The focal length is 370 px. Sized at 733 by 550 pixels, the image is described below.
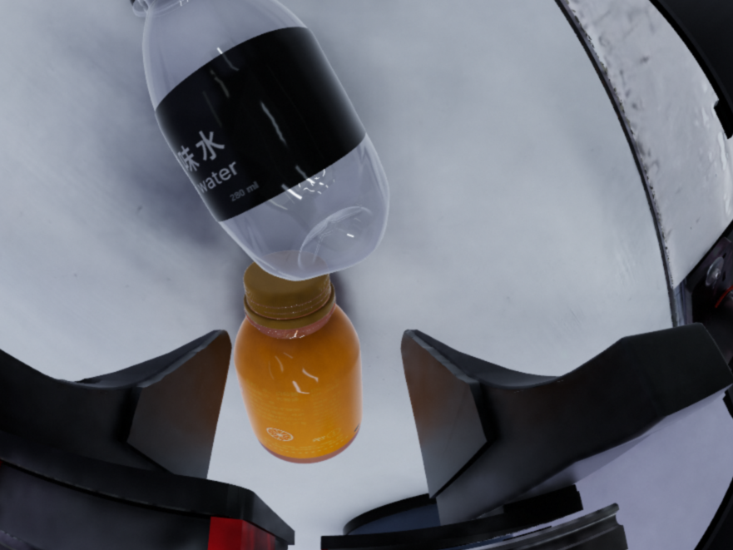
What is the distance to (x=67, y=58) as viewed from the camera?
11.0 cm

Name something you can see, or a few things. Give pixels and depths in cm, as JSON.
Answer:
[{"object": "orange plastic bottle", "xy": [279, 382], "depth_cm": 15.2}, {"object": "small clear plastic bottle", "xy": [229, 137], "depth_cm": 9.0}]

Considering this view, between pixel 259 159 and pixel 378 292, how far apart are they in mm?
128

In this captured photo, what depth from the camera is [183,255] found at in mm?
178

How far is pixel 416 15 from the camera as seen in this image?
13.1cm

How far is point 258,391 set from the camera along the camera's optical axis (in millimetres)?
157

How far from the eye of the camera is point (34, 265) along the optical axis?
0.164m

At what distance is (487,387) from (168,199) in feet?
0.523

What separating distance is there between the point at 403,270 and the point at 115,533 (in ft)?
0.618

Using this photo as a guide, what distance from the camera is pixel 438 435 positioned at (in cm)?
10.6

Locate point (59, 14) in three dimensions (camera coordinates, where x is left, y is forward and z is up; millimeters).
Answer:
(136, 96, 118)

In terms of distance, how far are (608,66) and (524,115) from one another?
63 millimetres

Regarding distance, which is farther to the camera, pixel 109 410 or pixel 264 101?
pixel 264 101

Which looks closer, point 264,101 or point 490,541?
point 264,101

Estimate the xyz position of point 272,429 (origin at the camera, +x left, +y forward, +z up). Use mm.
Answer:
(44, 170, -77)

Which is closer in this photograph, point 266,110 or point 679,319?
point 266,110

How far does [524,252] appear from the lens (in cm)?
21.1

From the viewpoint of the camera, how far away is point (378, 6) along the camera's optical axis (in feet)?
0.417
